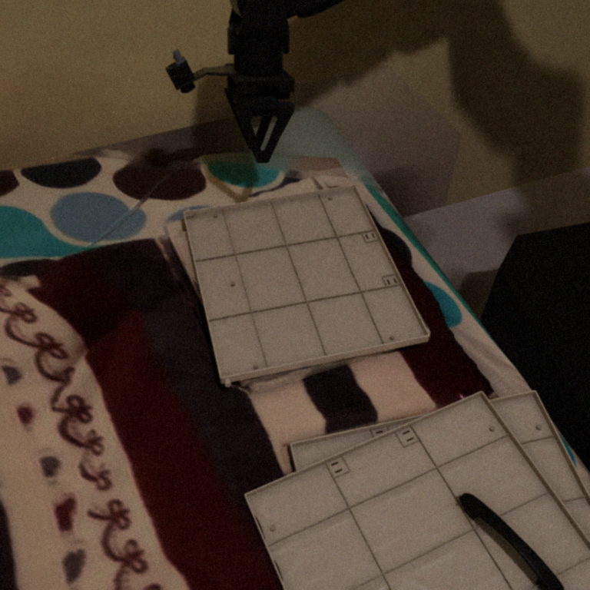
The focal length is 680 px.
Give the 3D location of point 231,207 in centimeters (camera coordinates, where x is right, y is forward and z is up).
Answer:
(-8.6, 92.7, 11.9)

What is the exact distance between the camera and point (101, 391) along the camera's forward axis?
2.446 feet

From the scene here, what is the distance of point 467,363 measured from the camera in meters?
0.814

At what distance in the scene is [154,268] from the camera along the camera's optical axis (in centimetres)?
88.4

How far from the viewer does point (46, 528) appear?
0.649 m

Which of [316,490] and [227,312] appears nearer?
[316,490]

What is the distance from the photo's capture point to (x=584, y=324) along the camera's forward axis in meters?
0.987

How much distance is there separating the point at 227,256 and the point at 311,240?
0.112 metres

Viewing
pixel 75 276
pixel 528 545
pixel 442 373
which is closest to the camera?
pixel 528 545

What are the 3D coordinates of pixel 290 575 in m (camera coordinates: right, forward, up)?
(-0.005, 0.628, -0.259)

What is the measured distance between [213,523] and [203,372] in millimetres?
179

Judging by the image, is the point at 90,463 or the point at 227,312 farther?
the point at 227,312

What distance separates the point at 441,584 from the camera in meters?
0.623

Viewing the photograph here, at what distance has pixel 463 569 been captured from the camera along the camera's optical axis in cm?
63.0

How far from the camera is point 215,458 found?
27.51 inches

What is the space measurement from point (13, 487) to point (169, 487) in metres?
0.156

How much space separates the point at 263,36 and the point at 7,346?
0.454 meters
